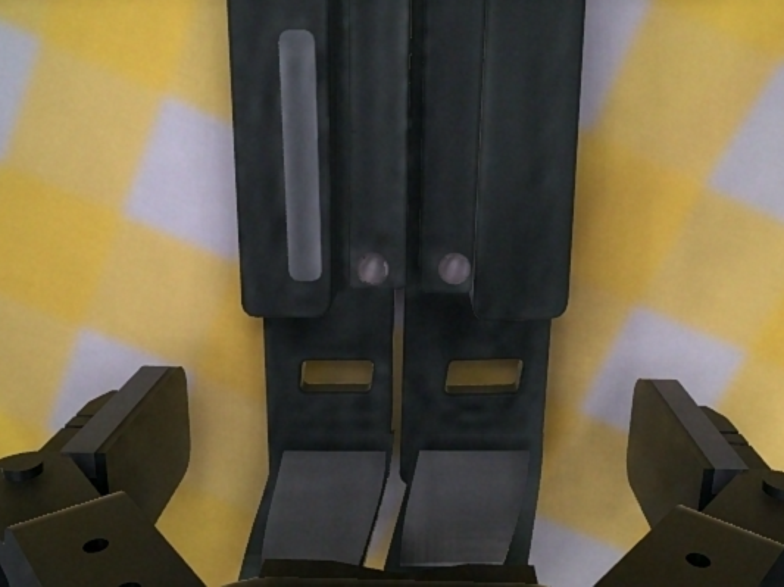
(1) To aim at the surface at 781,141, where should the TCP go, across and up or down?
Solution: Move 76 mm right and 50 mm up to align with the surface at 781,141.
(2) How far are the gripper fingertips from the surface at 405,428?
Solution: My estimate: 16 mm.
(3) Given the gripper's current pointing direction, how far ahead of the fingertips is the surface at 781,141?
Solution: 18 mm more.
